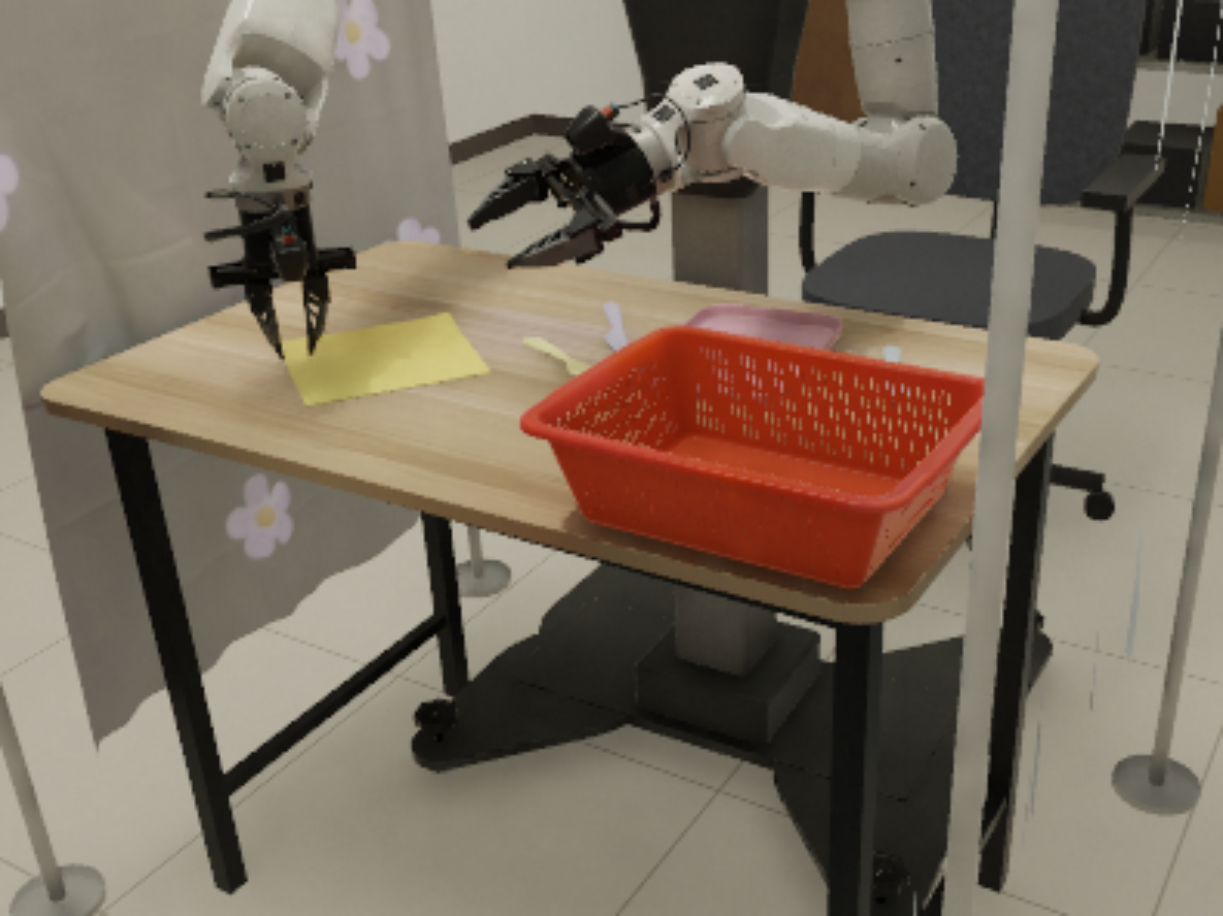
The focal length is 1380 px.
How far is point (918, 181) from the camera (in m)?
1.558
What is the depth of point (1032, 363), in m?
1.467
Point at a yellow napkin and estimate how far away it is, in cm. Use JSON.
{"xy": [441, 341], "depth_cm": 157.7}
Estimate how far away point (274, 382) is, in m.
1.495
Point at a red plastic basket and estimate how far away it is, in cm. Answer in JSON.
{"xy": [633, 484], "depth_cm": 112.5}
